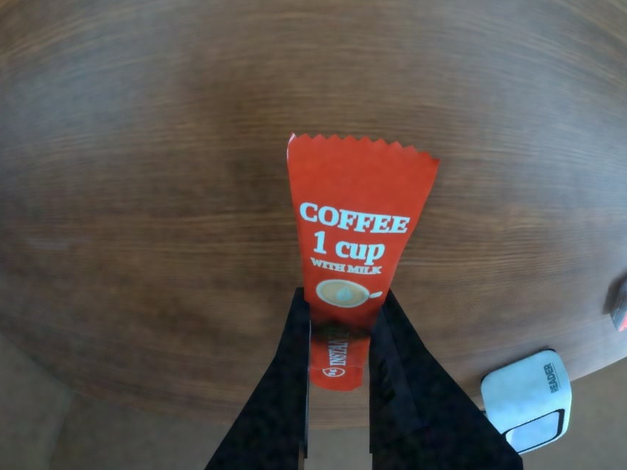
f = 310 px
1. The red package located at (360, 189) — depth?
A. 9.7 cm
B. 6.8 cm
B
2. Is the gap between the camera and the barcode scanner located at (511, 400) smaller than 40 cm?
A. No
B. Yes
B
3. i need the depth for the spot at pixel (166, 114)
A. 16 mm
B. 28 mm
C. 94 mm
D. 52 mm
C
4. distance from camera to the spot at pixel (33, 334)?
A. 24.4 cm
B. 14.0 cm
A
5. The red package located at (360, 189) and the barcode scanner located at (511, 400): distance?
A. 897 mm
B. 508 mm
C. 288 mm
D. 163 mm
C
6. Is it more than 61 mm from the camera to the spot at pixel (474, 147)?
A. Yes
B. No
A
